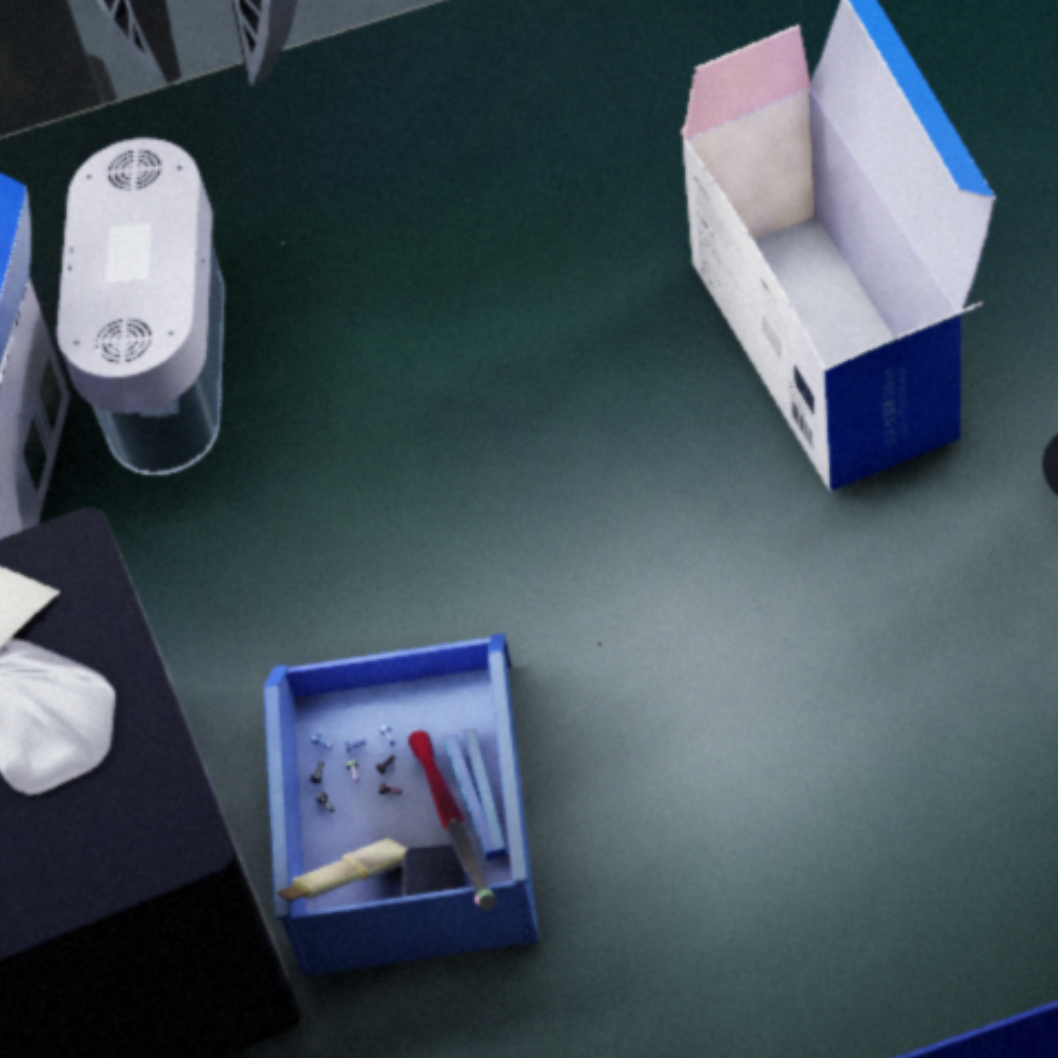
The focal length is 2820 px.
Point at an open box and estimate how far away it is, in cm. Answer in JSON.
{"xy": [777, 178], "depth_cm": 149.6}
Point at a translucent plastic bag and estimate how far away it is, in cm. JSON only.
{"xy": [65, 719], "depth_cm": 119.6}
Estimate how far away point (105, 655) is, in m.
1.218
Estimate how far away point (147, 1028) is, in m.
1.221
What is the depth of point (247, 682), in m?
1.388
